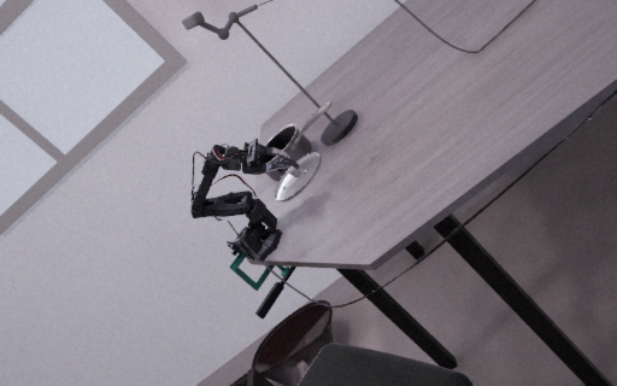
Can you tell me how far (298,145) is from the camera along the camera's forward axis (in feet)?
6.77

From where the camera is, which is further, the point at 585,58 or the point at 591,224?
the point at 591,224

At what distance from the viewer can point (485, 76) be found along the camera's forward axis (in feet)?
5.57

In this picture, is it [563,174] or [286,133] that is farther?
[563,174]

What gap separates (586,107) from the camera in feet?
4.47

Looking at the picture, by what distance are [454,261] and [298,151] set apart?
860 millimetres

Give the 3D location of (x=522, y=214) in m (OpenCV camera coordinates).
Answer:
(0.700, 0.069, 2.568)

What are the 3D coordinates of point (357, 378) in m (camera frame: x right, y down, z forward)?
(0.104, 0.393, 1.667)

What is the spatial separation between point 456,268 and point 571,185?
1.506 ft

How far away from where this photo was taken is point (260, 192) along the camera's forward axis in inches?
86.26

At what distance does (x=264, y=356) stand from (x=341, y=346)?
1.08 metres

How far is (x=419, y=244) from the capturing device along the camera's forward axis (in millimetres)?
2882

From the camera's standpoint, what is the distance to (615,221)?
2.23m

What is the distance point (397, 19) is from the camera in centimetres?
238.3

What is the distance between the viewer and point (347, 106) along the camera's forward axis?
7.119ft

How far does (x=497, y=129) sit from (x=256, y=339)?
1808mm

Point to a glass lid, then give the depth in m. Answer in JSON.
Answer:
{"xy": [292, 179], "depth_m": 1.775}

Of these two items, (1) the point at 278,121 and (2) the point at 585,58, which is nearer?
(2) the point at 585,58
